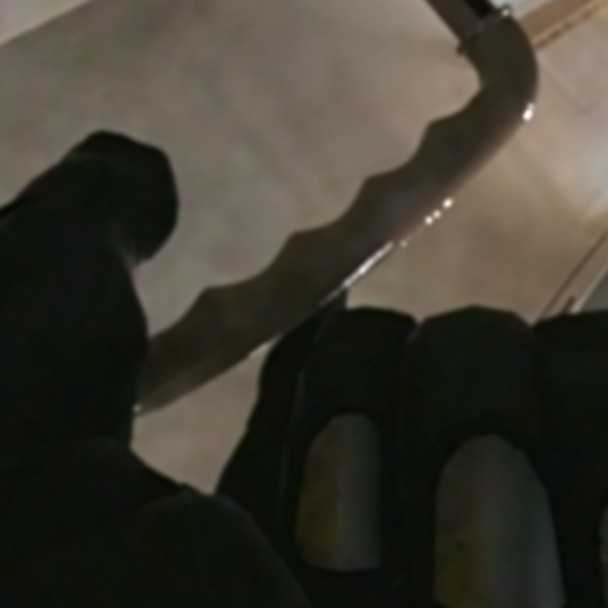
> Distance from point (425,190) to point (419,403)?
a) 9.9 cm
b) 5.4 cm
b)
> Distance from point (259,507) to point (341,217)?
a) 5.7 cm
b) 10.4 cm
c) 3.1 cm
d) 1.7 cm
a)
> Distance from point (118,163) to point (282,331)?
a) 1.9 cm
b) 4.2 cm
c) 0.9 cm
b)
> From this vantage point, how far off is point (118,163)?
a) 8.0 cm
b) 17.3 cm
a)
